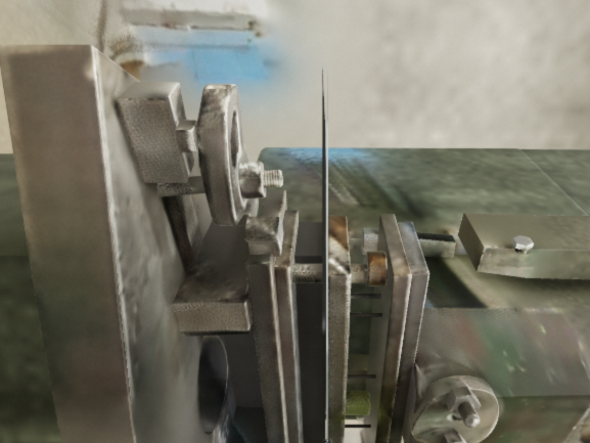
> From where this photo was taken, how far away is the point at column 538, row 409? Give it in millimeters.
495 mm
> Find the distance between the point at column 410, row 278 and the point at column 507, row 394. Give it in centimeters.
21.7 cm
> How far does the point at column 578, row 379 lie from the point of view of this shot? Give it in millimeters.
486 mm
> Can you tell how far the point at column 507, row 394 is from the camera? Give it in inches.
19.1 in
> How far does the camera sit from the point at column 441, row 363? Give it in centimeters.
50.5 cm
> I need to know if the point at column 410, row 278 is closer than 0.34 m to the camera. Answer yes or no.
no
